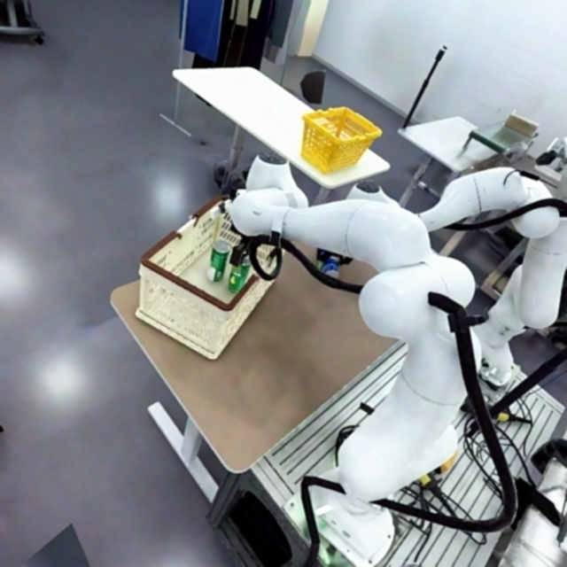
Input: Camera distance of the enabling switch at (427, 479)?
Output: 106.5 cm
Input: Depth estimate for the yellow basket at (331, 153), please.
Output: 177.8 cm
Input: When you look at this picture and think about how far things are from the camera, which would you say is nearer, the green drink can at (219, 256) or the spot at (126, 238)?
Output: the green drink can at (219, 256)
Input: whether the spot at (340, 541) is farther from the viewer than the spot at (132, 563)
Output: no
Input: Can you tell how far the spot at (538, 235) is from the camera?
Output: 103.4 cm
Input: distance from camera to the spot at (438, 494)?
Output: 104.4 cm
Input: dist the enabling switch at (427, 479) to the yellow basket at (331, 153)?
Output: 133.9 cm
